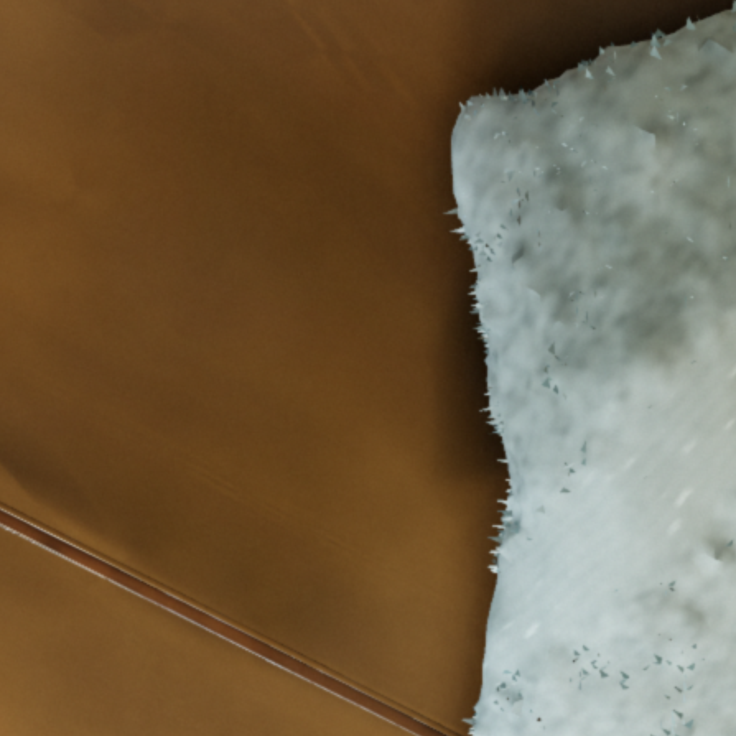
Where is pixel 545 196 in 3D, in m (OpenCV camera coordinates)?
(0.021, -0.020, 0.174)

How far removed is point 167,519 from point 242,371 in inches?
0.90

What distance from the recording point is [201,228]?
0.621 ft

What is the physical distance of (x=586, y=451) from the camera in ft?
0.57

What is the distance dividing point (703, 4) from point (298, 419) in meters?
0.08

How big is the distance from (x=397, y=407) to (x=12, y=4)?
7.2cm

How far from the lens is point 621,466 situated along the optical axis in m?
0.17

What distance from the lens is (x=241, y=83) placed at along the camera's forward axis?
187 millimetres

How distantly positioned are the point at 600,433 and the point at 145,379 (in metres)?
0.06

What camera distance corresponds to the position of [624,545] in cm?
17.4

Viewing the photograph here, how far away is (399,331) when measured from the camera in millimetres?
193

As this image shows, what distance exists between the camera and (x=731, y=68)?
17.0 cm

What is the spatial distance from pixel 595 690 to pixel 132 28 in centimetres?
10.3

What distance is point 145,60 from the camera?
18.6 centimetres

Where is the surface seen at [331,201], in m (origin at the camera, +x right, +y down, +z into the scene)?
(-0.005, -0.022, 0.190)

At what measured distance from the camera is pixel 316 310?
0.19 metres

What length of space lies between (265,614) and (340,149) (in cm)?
6.4

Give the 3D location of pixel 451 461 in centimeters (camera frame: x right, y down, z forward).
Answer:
(1.1, 1.3, 19.6)
